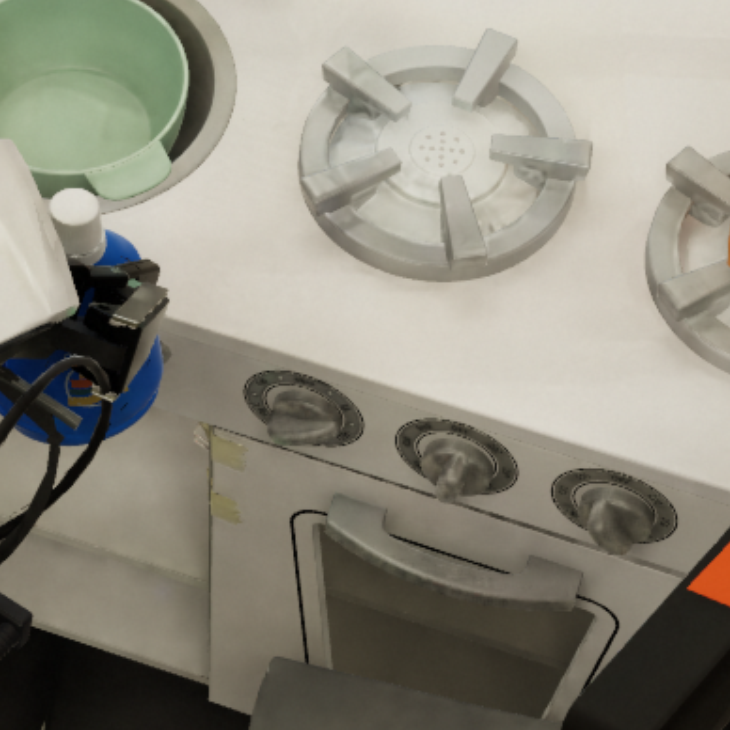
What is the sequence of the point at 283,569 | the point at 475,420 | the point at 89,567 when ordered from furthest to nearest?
1. the point at 89,567
2. the point at 283,569
3. the point at 475,420

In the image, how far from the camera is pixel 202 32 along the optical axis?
50.06 inches

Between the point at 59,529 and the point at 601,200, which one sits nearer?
the point at 601,200

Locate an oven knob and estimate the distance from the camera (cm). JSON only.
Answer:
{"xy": [454, 456], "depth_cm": 118.7}

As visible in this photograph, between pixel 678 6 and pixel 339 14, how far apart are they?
170 millimetres

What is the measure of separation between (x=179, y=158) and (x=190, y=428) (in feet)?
0.878

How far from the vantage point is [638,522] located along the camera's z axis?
3.872 ft

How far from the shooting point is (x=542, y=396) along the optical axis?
1.165 m

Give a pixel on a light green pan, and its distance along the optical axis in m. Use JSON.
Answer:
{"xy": [100, 46], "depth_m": 1.302}

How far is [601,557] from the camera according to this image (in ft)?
4.039

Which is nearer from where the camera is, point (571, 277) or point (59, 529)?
point (571, 277)

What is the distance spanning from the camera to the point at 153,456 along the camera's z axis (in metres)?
1.447

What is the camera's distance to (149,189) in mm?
1216

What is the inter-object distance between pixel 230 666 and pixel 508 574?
0.262 metres

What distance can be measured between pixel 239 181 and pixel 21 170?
39.0 cm

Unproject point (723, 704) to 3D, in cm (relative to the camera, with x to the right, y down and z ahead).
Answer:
(11.5, 10.9, 84.4)

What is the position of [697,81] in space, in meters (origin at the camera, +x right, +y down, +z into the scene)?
(0.162, -0.138, 1.272)

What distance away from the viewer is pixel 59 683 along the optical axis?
158.7 centimetres

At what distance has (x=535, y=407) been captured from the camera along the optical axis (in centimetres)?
116.1
